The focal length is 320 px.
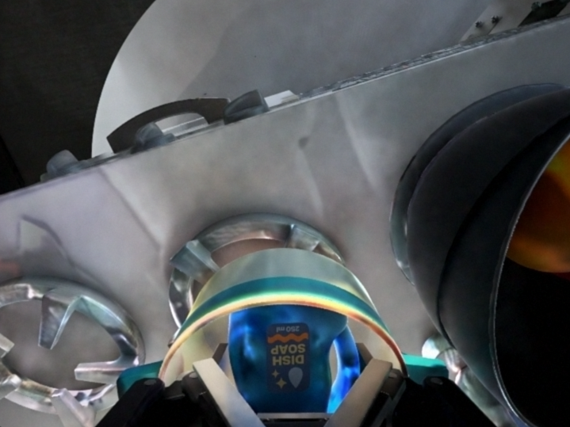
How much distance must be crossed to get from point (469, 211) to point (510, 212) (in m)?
0.018

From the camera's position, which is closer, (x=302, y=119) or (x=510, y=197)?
(x=510, y=197)

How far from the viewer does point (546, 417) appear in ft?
0.541

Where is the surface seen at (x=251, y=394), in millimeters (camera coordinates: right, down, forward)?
(-17, 91, 161)

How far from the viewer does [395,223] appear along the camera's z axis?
0.216 meters

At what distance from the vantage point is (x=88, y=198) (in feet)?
0.684

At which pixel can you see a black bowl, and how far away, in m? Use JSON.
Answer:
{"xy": [445, 195], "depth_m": 0.154}

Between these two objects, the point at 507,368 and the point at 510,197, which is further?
the point at 507,368

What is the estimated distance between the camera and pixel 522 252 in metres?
0.162

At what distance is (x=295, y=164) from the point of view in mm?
201

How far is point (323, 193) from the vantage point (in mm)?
209

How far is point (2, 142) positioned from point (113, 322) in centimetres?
161.4

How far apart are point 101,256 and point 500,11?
487mm

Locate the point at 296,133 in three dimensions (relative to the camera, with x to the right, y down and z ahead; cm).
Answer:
(0.7, -5.0, 19.4)

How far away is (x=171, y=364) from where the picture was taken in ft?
0.540

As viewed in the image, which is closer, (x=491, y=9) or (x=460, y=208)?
(x=460, y=208)

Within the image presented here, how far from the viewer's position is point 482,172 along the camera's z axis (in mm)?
139

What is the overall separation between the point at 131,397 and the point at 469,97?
232mm
